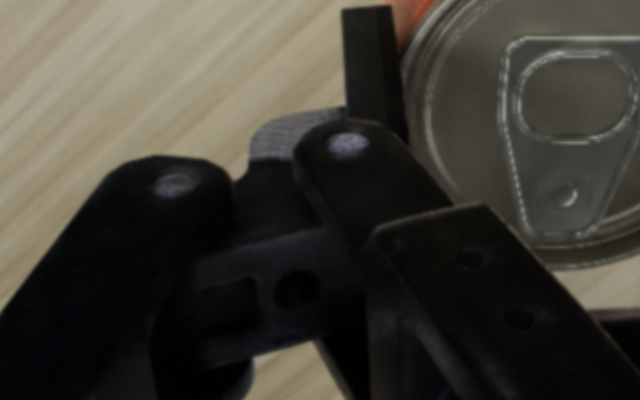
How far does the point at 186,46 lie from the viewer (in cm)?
37.8

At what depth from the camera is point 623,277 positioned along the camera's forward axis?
42.5 cm

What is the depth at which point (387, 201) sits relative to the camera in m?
0.11

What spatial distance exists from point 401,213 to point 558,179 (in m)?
0.06

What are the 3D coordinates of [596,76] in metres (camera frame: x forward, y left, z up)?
(0.158, -0.039, 0.017)

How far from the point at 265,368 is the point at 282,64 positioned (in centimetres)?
13.5

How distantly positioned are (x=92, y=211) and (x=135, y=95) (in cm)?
28.0

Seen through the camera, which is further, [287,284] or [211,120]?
[211,120]

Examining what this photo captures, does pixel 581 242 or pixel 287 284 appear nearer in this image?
pixel 287 284

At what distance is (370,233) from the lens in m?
0.11

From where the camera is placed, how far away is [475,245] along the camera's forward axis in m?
0.10

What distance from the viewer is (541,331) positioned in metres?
0.09

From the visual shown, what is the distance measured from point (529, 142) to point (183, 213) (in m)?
0.07

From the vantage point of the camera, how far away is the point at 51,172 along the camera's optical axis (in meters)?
0.41

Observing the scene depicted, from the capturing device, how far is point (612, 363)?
0.08 meters

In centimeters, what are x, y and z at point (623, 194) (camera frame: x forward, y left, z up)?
(16.9, -4.6, 0.1)

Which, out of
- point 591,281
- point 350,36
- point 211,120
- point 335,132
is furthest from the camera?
point 591,281

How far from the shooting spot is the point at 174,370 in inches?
5.04

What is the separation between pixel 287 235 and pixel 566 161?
6.1 centimetres

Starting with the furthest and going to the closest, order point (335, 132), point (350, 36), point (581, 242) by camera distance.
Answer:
point (581, 242) > point (350, 36) > point (335, 132)

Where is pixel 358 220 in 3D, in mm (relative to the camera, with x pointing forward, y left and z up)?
(109, -4, -2)

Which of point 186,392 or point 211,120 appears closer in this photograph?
point 186,392

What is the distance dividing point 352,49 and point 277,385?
326mm
